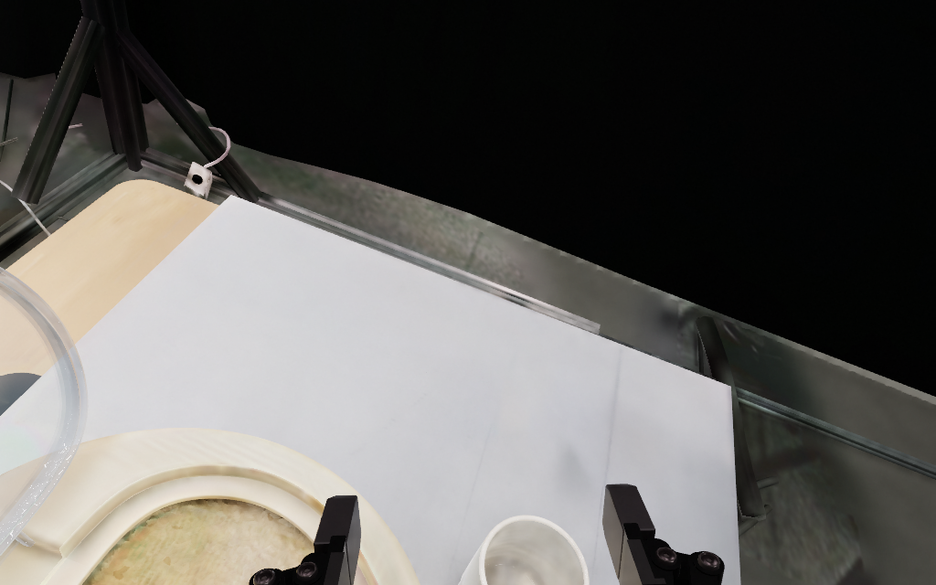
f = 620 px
- How far left or right should I steer the arm to line up with point (x=533, y=569) (mm)? Format: JSON Use signs: + is right.
- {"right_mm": 41}
- In the tool frame, what's the up/down move from the current aim to point (x=36, y=556) (mm)? Format: JSON Count up as positive.
- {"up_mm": -40}
- sideways and vertical correction to aim the gripper at point (x=193, y=531) (mm)? Format: JSON Use signs: + is right and up.
- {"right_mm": -109, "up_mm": -49}
- Could you work out how far sideways the hand needs to shift to line up with point (x=36, y=556) (mm)? Format: JSON Count right as positive.
- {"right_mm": -154}
